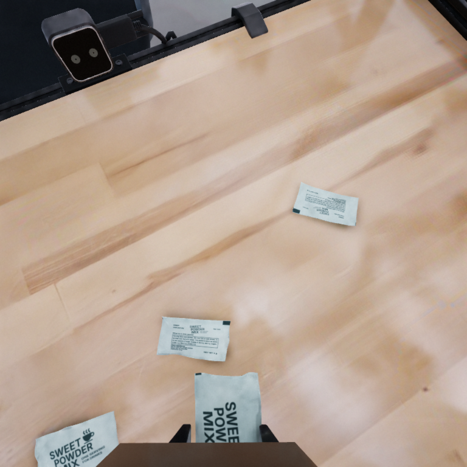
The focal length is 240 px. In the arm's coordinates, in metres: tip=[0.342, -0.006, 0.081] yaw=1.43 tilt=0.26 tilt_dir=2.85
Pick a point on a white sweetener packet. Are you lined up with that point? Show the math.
White sweetener packet: at (174, 333)
Spot straight below the gripper: (226, 378)
Gap right in the picture: about -0.045 m
Gap up in the picture: about 0.036 m
Picture right, in the arm's axes = (cos(yaw), sin(yaw)) = (cos(1.43), sin(1.43)) = (0.140, 0.990)
Picture up, in the arm's axes = (-sin(yaw), cos(yaw)) = (-0.990, 0.140)
Move = gap right * picture right + gap up * picture up = -0.045 * (0.140, 0.990) + 0.036 * (-0.990, 0.140) = (-0.042, -0.040) m
Goal = tip + move = (0.342, -0.006) + (-0.042, -0.040) = (0.300, -0.046) m
Distance to move = sqrt((-0.042)^2 + (-0.040)^2) = 0.058 m
Lined up (within 0.02 m)? 0.058 >= 0.02, so no
